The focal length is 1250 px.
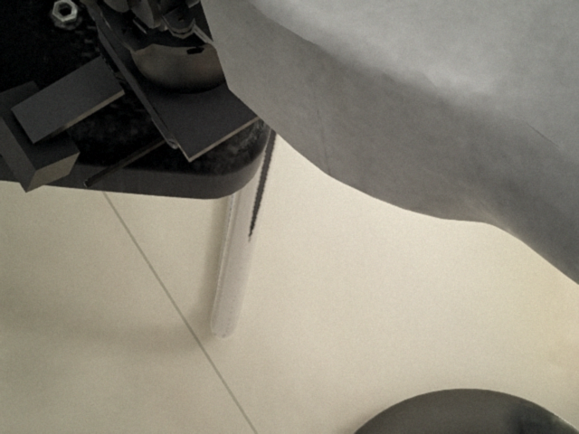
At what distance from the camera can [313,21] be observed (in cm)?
38.9

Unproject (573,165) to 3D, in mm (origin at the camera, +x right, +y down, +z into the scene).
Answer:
(82, -15, 364)

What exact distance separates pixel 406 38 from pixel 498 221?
7.0 centimetres

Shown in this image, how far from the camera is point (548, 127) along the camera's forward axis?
0.367 m

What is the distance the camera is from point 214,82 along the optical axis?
58.7 cm

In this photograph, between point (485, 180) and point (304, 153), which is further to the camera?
point (304, 153)

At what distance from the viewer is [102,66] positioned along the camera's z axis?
1.898ft

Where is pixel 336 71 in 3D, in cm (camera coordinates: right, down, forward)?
(1.5, -4.6, 39.3)

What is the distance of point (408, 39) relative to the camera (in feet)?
1.250

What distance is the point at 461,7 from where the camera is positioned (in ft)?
1.259

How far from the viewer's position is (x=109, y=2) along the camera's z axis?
1.614 feet

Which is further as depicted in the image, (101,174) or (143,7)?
(101,174)

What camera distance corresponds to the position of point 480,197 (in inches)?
15.80

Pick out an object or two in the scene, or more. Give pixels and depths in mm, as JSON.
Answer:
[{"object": "large nut", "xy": [59, 4], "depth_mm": 714}, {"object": "long black allen key", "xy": [99, 177], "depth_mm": 684}]

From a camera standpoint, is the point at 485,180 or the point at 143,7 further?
the point at 143,7

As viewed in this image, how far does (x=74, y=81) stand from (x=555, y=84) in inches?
10.80

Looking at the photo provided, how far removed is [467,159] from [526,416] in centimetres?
73.7
